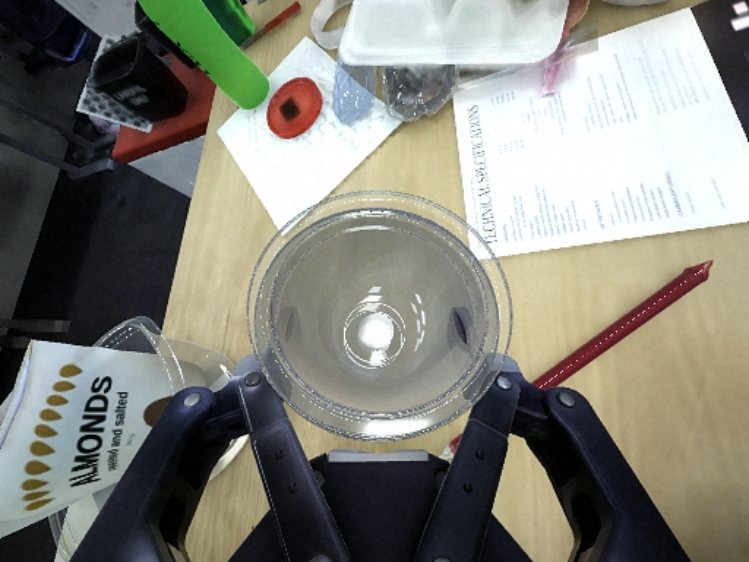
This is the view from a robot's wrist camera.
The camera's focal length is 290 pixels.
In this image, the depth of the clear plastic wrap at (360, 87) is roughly 357 mm.
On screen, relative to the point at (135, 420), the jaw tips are higher.
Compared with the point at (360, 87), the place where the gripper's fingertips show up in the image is lower.
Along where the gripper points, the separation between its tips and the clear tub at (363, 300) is 10 mm.
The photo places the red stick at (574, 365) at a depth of 222 mm.
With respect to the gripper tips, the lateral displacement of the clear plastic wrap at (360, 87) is 19 mm to the left.
